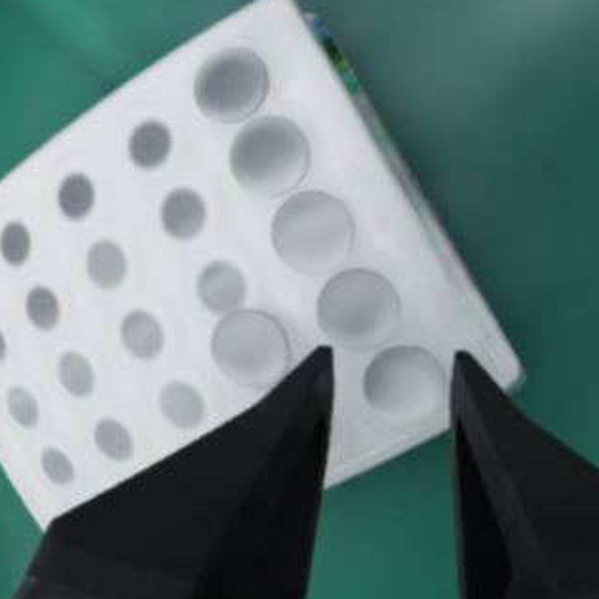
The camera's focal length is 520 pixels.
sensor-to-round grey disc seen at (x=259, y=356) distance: 12.7 centimeters
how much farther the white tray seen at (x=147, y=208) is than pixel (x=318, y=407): 3.3 centimeters
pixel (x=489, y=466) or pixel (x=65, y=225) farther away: pixel (x=65, y=225)
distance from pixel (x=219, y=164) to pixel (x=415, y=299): 5.8 centimeters
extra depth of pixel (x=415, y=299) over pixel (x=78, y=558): 7.5 centimeters
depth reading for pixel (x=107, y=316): 13.7 centimeters
